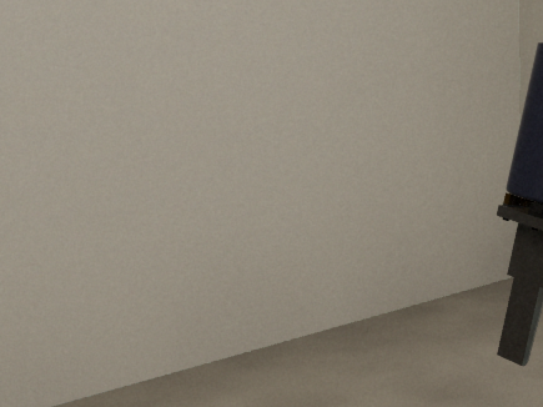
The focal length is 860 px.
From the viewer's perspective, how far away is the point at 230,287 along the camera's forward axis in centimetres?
248.0

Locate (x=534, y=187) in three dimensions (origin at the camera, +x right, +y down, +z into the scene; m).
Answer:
(0.141, -0.009, 0.449)

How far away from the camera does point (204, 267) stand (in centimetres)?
242.9

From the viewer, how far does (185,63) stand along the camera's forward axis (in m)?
2.359

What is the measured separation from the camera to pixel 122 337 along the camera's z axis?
2.308 metres

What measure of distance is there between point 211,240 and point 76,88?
521 millimetres

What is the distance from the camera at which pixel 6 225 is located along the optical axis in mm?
2132

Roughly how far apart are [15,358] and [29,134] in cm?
52.3

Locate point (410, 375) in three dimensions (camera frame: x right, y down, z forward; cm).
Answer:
(35.9, 44.7, 220.0)

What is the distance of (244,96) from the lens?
2.465 meters

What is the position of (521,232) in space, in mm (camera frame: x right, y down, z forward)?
(143, 16, 480)

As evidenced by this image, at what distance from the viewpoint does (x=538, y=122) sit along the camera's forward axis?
448 mm

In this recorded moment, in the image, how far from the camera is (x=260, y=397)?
2.140 meters

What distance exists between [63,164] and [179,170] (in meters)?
0.300

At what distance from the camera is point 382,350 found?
243.2 centimetres
